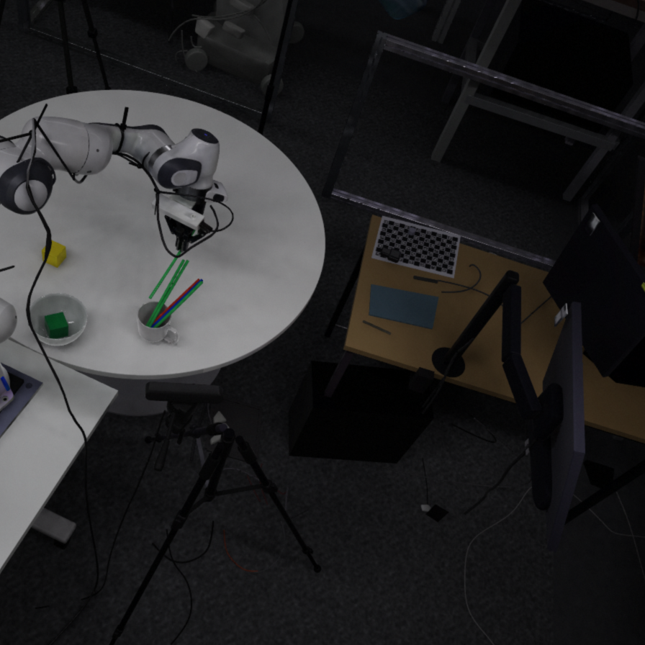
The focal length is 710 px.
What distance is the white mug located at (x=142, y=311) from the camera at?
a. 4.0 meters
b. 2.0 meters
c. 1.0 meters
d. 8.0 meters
b.

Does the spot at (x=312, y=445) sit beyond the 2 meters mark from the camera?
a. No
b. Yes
b.

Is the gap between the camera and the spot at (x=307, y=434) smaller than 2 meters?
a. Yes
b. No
b.

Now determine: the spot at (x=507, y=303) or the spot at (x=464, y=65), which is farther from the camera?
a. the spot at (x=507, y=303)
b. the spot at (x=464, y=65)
b.

